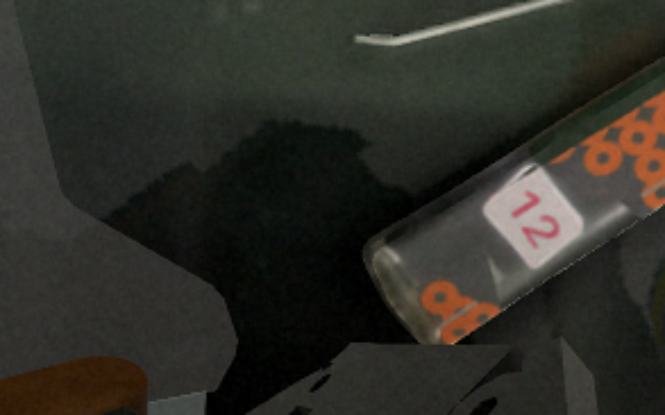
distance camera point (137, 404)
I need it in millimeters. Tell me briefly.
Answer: Depth: 160 millimeters.
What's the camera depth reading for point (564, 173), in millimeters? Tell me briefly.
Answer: Depth: 181 millimeters.
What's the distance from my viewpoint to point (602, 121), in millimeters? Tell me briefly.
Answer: Estimated at 180 millimeters.
